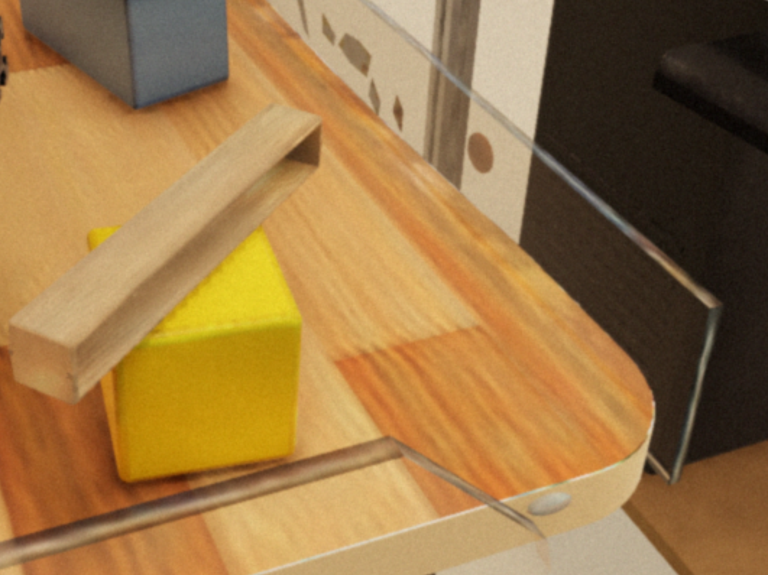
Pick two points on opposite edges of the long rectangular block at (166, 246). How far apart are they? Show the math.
True size ~ 1.4 cm
Edges: (136, 214), (200, 282)
Size in the image = sqrt((200 - 136)**2 + (282 - 214)**2) = 93 px
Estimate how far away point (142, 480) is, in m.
0.178
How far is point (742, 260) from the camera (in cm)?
60.1
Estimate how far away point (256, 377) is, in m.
0.171
